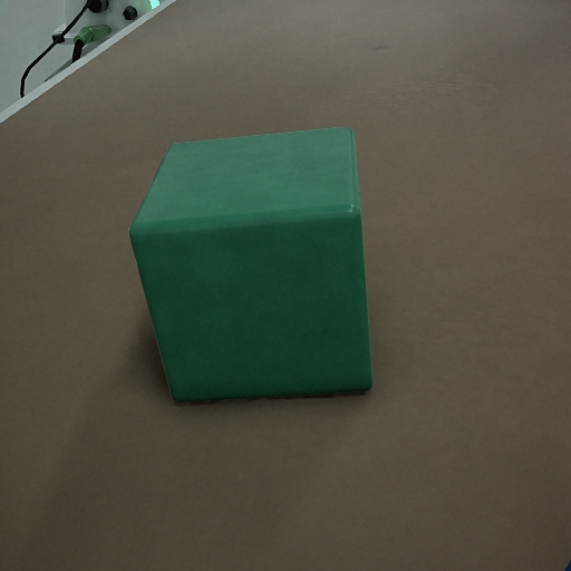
How much distance lies between the green block seen at x=292, y=300 and the spot at x=545, y=209, point to point, in metres? Tell me briefly.
I get 0.121 m.
What's the depth to the green block seen at x=292, y=300, in metres? Tell me briefly.
0.162 m or so.
Which one is less deep in the scene, the spot at x=545, y=209 or the spot at x=137, y=415? Tell me briefly.
I'd say the spot at x=137, y=415.
Camera distance of the spot at x=163, y=269, in metres? Tell me briefly.
It's 0.160 m away.
What is the depth value of the spot at x=85, y=11, in metres? Tell me briefly.
Looks like 0.969 m.
Looking at this photo, what's the depth of the spot at x=52, y=173, in metres? Tell me briefly.
Close to 0.325 m.
